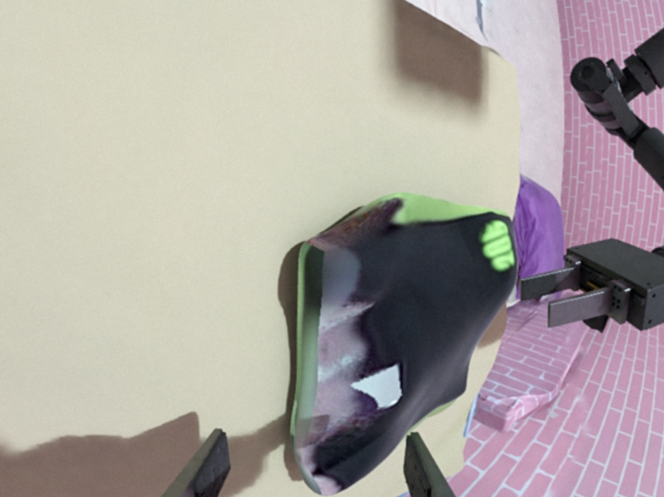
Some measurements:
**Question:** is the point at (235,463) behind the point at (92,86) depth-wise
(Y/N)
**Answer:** Y.

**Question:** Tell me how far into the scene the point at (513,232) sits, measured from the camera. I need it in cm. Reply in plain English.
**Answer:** The distance from the camera to the point at (513,232) comes out to 30.8 cm.

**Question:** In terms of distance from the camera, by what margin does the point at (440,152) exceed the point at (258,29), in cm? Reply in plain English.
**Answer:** From the camera, the point at (440,152) is more distant than the point at (258,29) by 12.1 cm.

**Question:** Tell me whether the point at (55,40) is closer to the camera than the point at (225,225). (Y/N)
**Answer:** Y.

